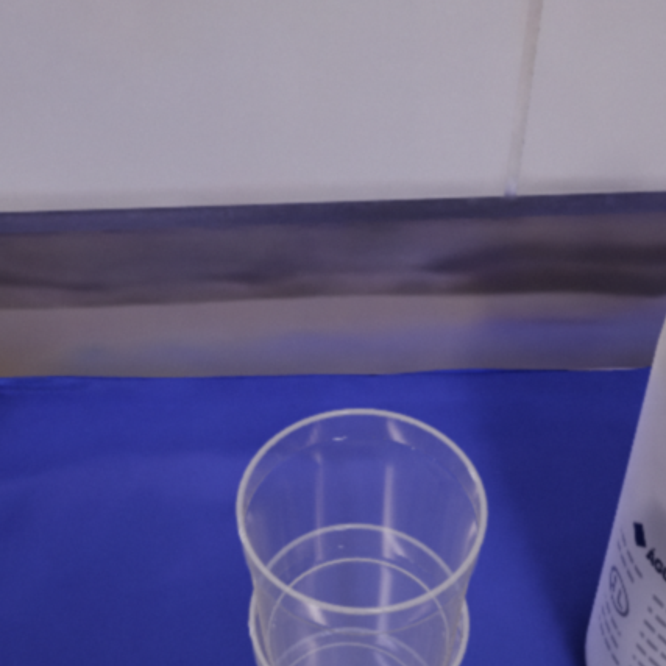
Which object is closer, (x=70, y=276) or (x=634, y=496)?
(x=634, y=496)

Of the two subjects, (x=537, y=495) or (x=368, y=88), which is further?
(x=537, y=495)

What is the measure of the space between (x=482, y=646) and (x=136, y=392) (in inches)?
7.18

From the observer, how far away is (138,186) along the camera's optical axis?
1.358 feet

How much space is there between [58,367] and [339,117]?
0.177m

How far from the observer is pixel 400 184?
41.7 centimetres

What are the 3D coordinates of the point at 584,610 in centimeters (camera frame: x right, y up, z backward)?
(9.2, -10.2, -41.4)

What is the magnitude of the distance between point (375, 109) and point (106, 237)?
0.117 meters

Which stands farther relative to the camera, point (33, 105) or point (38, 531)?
point (38, 531)

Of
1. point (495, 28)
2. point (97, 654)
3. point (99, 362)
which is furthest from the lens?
point (99, 362)

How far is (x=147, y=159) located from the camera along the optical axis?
40.6 centimetres

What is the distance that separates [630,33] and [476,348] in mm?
156

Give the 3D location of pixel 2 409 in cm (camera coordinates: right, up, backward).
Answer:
(-14.3, -3.3, -48.4)

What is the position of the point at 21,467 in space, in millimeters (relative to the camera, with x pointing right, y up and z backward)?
(-129, -55, -463)

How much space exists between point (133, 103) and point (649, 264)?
0.691 feet

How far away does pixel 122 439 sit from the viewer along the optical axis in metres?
0.472

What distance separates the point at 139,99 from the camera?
38.7 centimetres

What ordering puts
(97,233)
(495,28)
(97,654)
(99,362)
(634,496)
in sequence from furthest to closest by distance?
(99,362) → (97,233) → (97,654) → (495,28) → (634,496)

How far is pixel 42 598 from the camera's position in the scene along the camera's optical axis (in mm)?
420

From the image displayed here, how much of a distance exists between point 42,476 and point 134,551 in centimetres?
5.6

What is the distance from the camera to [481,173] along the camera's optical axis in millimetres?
414

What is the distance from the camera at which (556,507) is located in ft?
1.461

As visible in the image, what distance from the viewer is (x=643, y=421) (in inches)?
11.85
